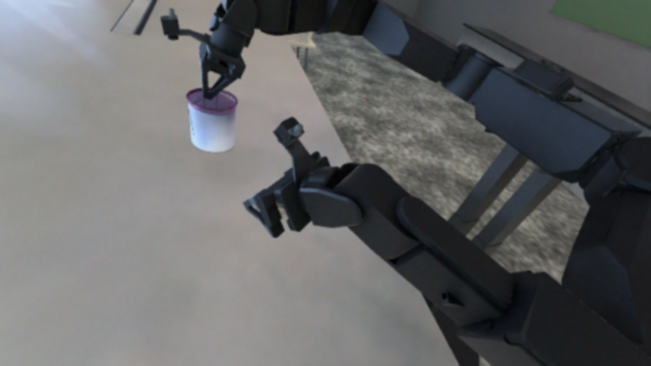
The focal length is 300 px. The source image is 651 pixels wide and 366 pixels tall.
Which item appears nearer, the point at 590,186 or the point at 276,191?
the point at 276,191

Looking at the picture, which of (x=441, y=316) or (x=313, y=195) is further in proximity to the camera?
(x=441, y=316)

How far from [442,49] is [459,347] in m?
1.250

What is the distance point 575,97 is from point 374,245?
551 mm

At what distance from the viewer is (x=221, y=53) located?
20.26 inches

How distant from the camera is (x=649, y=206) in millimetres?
414

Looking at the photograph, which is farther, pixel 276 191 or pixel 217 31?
pixel 217 31

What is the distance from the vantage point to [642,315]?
0.338 m

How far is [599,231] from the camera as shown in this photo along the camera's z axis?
41.6cm

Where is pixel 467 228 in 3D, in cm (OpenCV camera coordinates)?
(45.1, 14.4, 94.5)

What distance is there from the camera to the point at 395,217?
1.052 feet

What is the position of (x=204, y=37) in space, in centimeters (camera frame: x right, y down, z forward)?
(-21.4, -25.9, 52.7)

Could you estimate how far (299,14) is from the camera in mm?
551

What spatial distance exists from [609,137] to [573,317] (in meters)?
0.359

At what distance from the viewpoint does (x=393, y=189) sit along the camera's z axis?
343 millimetres

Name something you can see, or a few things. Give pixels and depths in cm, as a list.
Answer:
- purple mesh bin (202, 119): 53.7 cm

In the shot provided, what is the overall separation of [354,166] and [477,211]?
0.668 metres

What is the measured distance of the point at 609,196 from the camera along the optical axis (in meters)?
0.457
